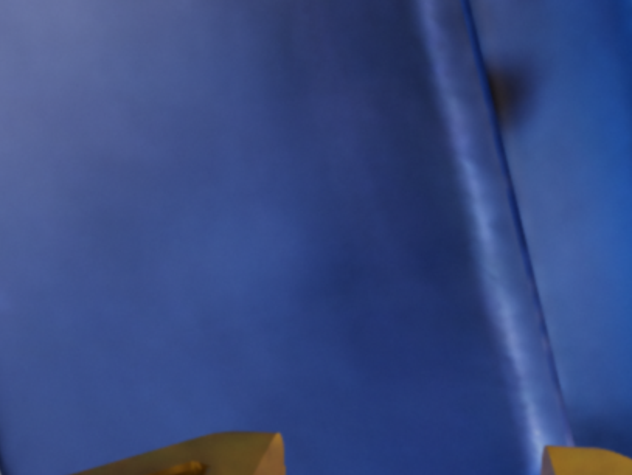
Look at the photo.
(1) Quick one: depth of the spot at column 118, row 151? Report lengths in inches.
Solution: Approximately 7 in.
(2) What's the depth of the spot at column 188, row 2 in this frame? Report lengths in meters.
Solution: Approximately 0.17 m.
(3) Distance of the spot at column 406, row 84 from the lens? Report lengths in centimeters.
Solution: Roughly 17 cm.
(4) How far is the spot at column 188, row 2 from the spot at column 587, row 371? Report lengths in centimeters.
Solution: About 9 cm, straight-line.
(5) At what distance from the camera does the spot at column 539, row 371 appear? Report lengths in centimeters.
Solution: Approximately 19 cm.
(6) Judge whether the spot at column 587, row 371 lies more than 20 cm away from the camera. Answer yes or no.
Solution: no
